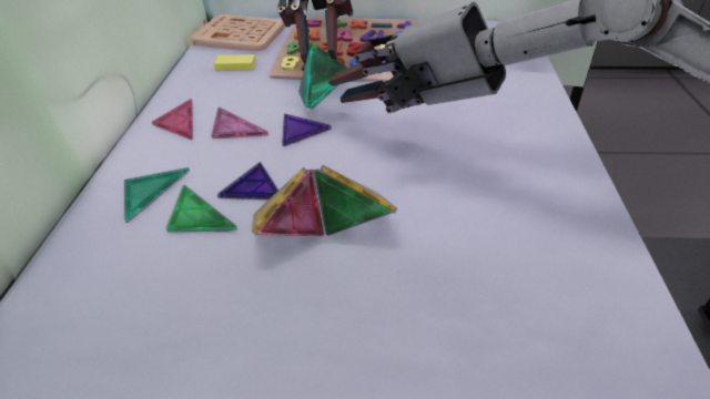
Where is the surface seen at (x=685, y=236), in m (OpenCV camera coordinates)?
(1.005, 0.113, 1.559)

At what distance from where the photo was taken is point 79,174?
1.919ft

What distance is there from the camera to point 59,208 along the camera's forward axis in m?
0.55

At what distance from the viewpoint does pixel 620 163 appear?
1847 millimetres

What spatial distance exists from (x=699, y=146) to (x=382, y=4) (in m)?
1.58

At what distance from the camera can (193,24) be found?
913 millimetres

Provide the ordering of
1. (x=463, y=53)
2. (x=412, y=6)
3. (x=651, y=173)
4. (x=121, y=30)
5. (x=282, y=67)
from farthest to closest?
(x=651, y=173)
(x=412, y=6)
(x=282, y=67)
(x=121, y=30)
(x=463, y=53)

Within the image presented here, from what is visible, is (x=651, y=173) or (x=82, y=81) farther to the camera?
(x=651, y=173)

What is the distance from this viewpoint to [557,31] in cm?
42.7

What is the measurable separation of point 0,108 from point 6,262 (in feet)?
0.47

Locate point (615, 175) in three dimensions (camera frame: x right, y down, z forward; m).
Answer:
(0.910, -0.083, 1.793)

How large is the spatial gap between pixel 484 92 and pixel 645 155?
166.6cm

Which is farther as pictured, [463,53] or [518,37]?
[463,53]

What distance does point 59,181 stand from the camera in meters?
0.55

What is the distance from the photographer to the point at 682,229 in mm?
1582

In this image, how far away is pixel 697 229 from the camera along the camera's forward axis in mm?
1581

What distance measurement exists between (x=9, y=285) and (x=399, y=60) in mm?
440
